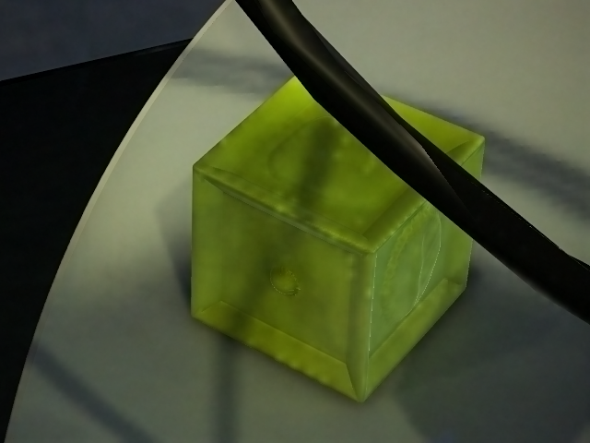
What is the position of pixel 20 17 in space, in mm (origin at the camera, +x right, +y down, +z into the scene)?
(-232, -172, 1761)

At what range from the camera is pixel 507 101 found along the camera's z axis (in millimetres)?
625

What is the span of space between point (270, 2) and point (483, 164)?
0.38 meters

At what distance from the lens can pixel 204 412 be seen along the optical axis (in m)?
0.53

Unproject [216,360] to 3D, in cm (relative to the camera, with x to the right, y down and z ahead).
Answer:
(-2.0, 3.6, 53.9)

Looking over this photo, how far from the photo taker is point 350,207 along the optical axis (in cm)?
51.2

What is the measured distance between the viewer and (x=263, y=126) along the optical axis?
53.1 cm

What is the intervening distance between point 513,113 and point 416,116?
9.2 centimetres

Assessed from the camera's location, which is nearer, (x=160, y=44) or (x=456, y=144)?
(x=456, y=144)

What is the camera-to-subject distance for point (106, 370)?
1.755ft

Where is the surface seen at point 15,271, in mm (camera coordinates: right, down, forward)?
(-219, 39, 1629)

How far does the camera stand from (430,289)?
1.800ft

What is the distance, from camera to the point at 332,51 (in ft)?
0.77

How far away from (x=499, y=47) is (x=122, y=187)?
133mm

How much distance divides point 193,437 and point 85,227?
83 millimetres

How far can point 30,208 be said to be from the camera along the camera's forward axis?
1.69 metres

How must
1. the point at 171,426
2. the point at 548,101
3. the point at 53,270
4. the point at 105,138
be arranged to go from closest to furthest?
the point at 171,426, the point at 548,101, the point at 53,270, the point at 105,138

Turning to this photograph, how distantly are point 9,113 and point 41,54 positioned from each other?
6.1 cm

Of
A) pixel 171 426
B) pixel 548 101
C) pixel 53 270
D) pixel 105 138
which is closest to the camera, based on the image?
pixel 171 426

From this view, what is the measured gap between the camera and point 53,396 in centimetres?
52.8

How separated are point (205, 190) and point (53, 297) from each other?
0.201ft

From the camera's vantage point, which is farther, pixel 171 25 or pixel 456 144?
pixel 171 25

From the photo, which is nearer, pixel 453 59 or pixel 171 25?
pixel 453 59
